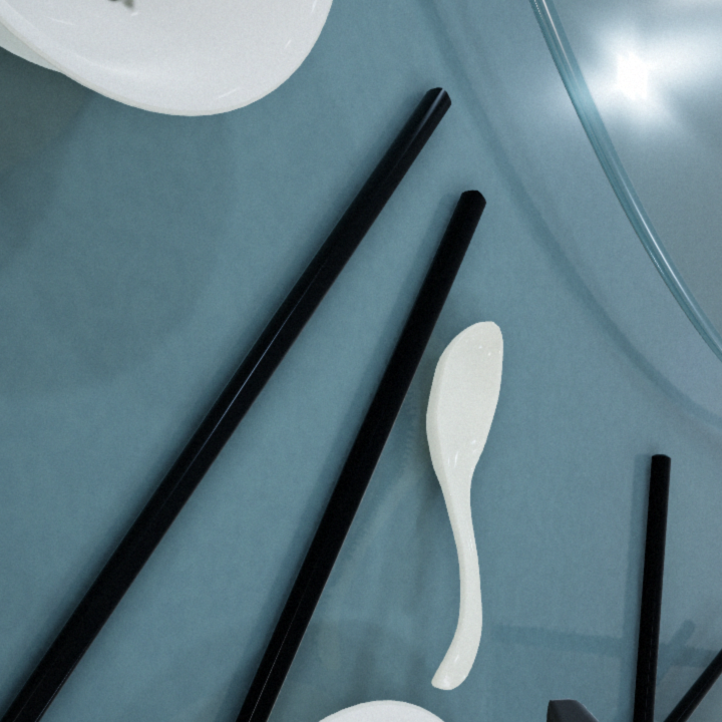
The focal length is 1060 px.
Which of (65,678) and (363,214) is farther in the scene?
(363,214)

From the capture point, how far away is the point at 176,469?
0.25m

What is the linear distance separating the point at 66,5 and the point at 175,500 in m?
0.11

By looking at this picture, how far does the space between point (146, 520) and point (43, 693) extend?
0.04 meters

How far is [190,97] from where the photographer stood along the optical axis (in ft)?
0.68

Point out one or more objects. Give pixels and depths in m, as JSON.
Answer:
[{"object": "white spoon", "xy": [459, 389], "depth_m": 0.349}]

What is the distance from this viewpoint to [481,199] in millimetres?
355

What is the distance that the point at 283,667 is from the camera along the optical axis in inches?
10.79

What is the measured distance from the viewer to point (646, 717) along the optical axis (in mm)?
439

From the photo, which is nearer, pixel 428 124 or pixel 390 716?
pixel 390 716

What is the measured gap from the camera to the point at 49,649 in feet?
0.74

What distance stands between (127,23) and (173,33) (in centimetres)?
1.0

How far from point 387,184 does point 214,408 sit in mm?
94

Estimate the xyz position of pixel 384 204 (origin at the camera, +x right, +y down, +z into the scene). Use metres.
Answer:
(0.007, -0.047, 0.315)

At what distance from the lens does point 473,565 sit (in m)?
0.32

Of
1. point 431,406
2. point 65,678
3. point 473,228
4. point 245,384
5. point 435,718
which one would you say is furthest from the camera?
point 473,228

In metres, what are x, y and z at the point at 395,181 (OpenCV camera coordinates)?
(0.010, -0.054, 0.319)

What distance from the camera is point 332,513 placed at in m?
0.29
